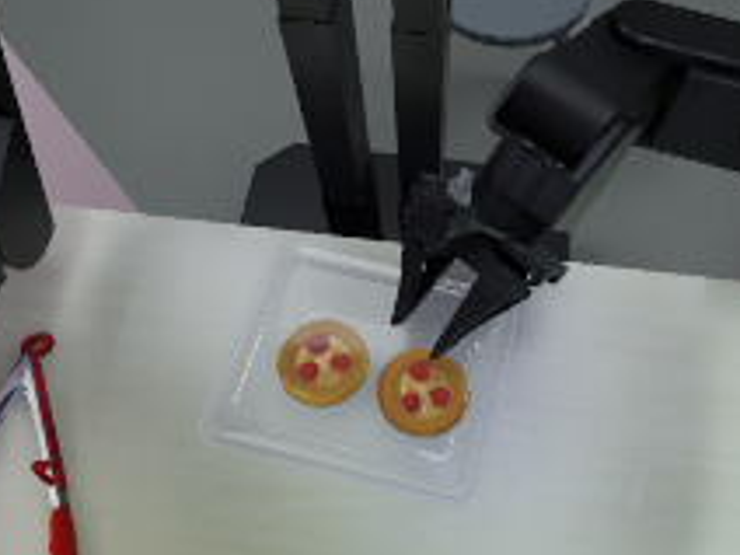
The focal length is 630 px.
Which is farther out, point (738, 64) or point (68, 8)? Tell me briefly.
Point (68, 8), by depth.
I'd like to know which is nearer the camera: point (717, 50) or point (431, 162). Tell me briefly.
Point (717, 50), by the look of it.
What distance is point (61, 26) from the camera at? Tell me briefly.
It's roughly 180.9 cm from the lens.
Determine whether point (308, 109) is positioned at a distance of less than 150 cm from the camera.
yes
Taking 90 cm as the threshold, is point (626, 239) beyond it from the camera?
yes
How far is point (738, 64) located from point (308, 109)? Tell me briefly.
approx 40.1 cm
